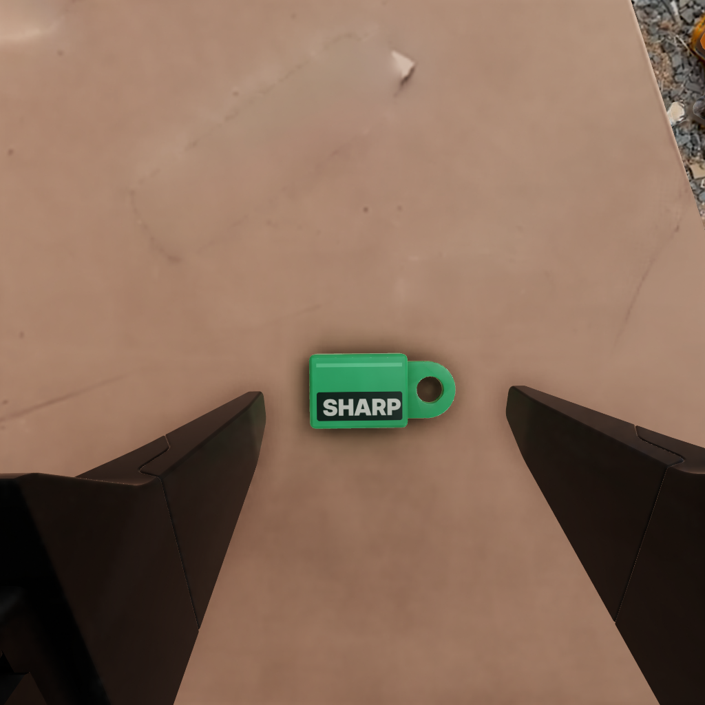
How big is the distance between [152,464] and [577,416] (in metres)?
0.09

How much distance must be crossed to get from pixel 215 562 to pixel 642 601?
8.3 cm

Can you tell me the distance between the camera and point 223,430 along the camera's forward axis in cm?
8.3

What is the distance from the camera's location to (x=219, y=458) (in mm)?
81

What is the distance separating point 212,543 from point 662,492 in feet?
0.28

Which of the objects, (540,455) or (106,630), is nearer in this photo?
(106,630)

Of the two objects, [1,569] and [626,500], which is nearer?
[1,569]

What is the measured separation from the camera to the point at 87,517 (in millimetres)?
47

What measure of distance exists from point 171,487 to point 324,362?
6.9 centimetres

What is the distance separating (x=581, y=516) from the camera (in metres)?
0.08

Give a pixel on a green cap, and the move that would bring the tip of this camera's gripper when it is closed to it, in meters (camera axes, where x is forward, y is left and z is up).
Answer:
(352, 386), offset (0.013, 0.010, 0.004)

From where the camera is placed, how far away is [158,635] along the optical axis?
62 mm

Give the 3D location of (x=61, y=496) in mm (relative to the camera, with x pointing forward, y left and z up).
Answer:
(44, 34, -17)

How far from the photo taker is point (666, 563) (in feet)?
0.20

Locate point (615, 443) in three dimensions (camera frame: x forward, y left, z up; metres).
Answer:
(0.071, -0.050, -0.017)

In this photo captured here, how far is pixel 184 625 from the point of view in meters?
0.07

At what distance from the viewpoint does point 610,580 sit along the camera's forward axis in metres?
0.07

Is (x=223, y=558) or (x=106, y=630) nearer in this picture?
(x=106, y=630)
